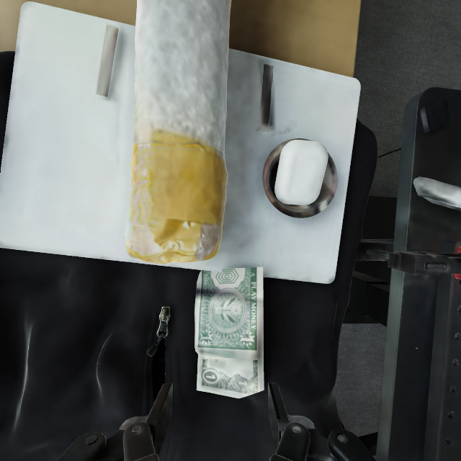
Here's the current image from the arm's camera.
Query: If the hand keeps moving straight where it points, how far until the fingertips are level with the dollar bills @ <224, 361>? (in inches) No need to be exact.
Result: 3in
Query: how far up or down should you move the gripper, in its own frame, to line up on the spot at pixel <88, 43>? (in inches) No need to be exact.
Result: 10in up
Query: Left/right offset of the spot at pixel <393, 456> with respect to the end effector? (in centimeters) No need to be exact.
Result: 17cm right
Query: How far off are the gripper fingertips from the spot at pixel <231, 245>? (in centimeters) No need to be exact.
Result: 11cm
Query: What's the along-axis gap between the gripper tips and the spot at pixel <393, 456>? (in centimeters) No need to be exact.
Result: 8cm
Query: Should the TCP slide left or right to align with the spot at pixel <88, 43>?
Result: left
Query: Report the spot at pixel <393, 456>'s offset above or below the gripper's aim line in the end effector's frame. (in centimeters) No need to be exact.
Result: 11cm down
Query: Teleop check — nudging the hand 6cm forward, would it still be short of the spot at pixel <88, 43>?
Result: no
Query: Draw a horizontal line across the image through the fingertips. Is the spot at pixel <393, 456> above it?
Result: no
